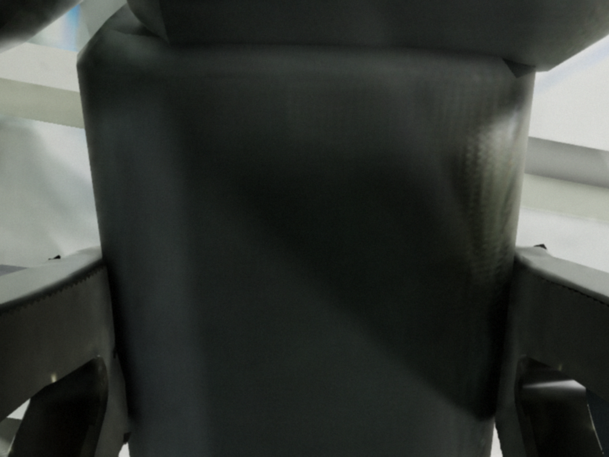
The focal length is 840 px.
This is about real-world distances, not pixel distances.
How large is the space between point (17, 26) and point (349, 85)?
29 mm

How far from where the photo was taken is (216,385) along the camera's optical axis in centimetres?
8.5

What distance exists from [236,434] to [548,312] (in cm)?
3.4

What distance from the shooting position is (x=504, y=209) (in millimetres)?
79

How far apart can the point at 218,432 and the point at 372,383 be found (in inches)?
0.67

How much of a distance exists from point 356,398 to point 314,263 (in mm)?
16

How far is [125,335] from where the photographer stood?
8.6cm

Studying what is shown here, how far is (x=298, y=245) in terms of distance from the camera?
78 millimetres

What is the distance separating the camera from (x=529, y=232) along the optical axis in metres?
0.16

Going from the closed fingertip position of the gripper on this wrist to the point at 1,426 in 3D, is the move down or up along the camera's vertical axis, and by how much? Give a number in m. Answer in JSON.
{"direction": "down", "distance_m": 0.079}

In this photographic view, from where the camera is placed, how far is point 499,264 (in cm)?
8.2

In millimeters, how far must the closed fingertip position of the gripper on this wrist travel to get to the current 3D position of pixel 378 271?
18

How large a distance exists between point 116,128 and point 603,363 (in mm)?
45

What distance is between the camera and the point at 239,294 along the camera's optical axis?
0.08 metres

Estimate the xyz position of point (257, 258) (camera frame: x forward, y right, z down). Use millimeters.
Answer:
(79, -4, 3)

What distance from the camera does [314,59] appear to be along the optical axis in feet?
0.24

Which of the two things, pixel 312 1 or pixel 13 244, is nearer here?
pixel 312 1

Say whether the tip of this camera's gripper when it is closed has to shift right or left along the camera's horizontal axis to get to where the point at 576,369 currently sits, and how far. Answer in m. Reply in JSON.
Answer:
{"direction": "right", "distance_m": 0.022}

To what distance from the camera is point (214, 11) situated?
0.224 feet

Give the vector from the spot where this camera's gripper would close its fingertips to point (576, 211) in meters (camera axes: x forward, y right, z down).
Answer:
(0.063, 0.051, -0.011)

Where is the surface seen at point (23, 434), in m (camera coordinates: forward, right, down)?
(0.081, -0.027, 0.020)

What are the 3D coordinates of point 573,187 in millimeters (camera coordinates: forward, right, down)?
(169, 54, -8)

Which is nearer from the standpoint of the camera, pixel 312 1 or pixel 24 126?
pixel 312 1

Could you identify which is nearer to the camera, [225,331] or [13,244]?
[225,331]

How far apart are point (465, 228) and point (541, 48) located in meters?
0.02
